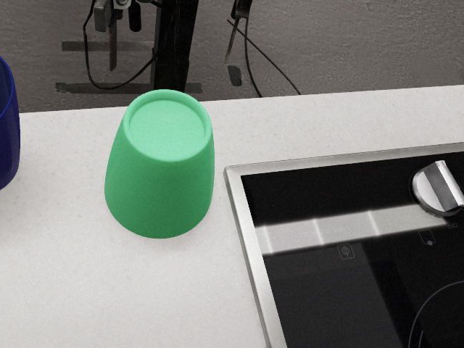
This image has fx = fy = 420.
Q: Measure the width of the green cup located at [156, 148] from the image. (in cm)
A: 6.5 cm
Q: What is the real-world size of the stove knob at its longest, in cm?
A: 4.1 cm
Q: How long is the green cup located at [156, 148], in cm?
A: 9.8 cm
Q: How far does the camera sit from the green cup located at [156, 148], in cm?
A: 23.5 cm
